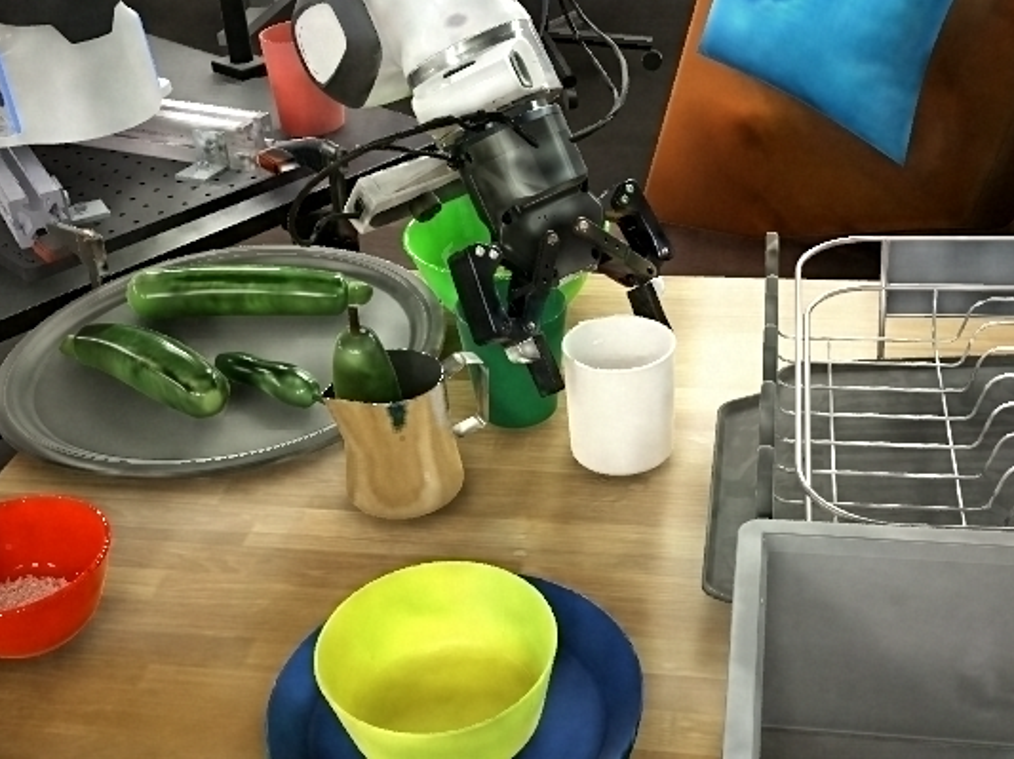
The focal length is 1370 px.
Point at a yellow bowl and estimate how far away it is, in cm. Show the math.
Pixel: (444, 626)
Endpoints: (314, 660), (553, 660)
Apparent span = 553 - 314 = 239 px
Actual span ≈ 11.7 cm
Distance from the camera = focal length * actual span / apparent span = 1370 * 11.7 / 239 = 67.1 cm
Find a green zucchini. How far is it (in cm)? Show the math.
Pixel: (168, 368)
Endpoints: (135, 389), (163, 334)
Apparent span = sqrt((163 - 135)^2 + (389 - 334)^2) = 62 px
Actual span ≈ 4.4 cm
Distance from the camera = focal length * actual span / apparent span = 1370 * 4.4 / 62 = 97.2 cm
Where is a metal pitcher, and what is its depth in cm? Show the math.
Pixel: (396, 467)
Endpoints: (396, 348), (438, 509)
Apparent span = sqrt((438 - 396)^2 + (509 - 348)^2) = 166 px
Actual span ≈ 10.6 cm
Distance from the camera = focal length * actual span / apparent span = 1370 * 10.6 / 166 = 87.5 cm
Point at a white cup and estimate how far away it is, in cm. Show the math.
Pixel: (628, 428)
Endpoints: (618, 316), (618, 475)
Apparent span = 475 - 316 = 159 px
Actual span ≈ 10.4 cm
Distance from the camera = focal length * actual span / apparent span = 1370 * 10.4 / 159 = 89.6 cm
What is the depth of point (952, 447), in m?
0.801
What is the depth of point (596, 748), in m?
0.668
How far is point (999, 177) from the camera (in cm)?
260.9
